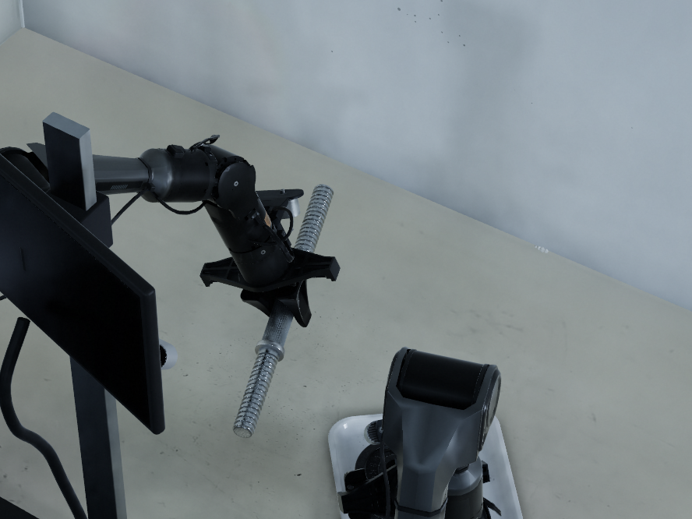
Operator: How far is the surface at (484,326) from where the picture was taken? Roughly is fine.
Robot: roughly 2.7 m
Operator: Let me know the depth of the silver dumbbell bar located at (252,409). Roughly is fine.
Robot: roughly 2.4 m
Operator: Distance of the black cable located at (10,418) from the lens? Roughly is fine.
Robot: roughly 1.9 m
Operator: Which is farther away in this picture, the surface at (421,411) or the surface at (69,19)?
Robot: the surface at (69,19)
